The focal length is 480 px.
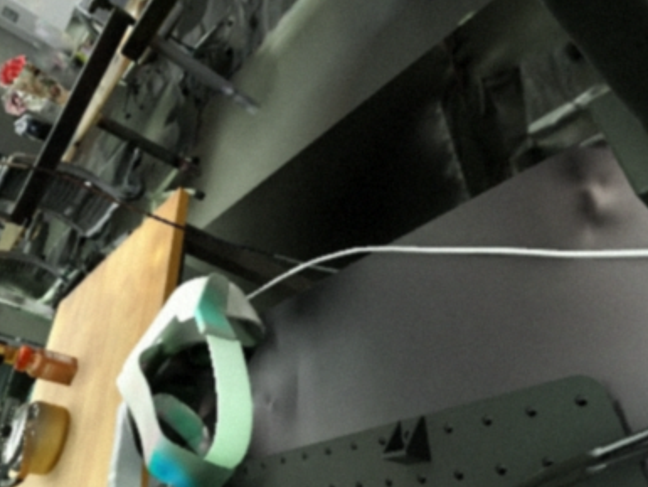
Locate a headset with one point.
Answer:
(170, 364)

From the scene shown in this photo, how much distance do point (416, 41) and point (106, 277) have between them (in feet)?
4.696

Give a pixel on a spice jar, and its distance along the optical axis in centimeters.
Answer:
(61,363), 83.4 centimeters

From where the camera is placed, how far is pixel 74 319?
995 millimetres

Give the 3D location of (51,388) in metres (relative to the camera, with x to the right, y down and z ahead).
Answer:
(-0.571, 0.304, 0.931)

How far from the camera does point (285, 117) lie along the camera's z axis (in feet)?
7.709

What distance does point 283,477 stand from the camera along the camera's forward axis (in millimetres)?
381

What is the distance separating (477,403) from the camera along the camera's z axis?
30.1 cm

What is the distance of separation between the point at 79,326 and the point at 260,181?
1.431 meters

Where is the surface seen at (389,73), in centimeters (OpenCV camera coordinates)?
(23.1, -64.4, 187.0)

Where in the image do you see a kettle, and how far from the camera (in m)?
(41, 457), 0.723 m

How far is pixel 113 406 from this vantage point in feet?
2.224

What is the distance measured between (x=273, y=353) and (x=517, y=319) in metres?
0.232

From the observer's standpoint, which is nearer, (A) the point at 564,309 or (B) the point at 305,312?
(A) the point at 564,309

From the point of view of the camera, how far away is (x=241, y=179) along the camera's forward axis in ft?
7.993

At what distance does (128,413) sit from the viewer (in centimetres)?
44.8

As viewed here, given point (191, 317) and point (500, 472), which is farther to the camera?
point (191, 317)

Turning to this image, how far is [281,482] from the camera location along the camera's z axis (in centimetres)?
38.0

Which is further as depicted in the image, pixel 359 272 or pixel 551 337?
pixel 359 272

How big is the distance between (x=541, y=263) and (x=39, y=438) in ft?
2.543
